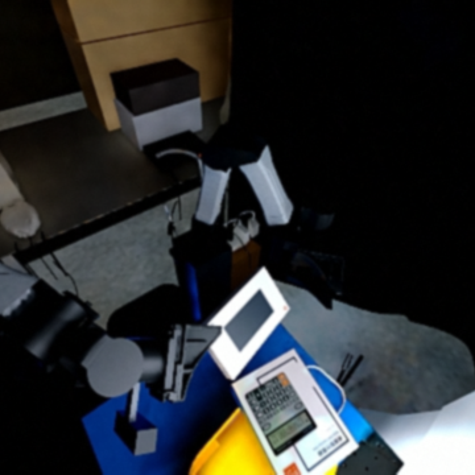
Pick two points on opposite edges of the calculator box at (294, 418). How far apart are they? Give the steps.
Physical size: about 13.9 cm
Opposite edges: (255, 441), (328, 399)
Size in the image = sqrt((328 - 255)^2 + (441 - 399)^2) = 84 px
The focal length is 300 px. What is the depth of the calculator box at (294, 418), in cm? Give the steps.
Distance from the camera = focal length * physical size / size in the image = 300 * 13.9 / 84 = 49.6 cm
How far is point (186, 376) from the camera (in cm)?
42.5
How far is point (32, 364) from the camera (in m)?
0.72
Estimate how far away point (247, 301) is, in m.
0.53
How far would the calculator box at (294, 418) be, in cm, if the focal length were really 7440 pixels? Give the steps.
Distance from the camera = focal length * physical size / size in the image = 7440 * 13.9 / 84 = 1231.1 cm
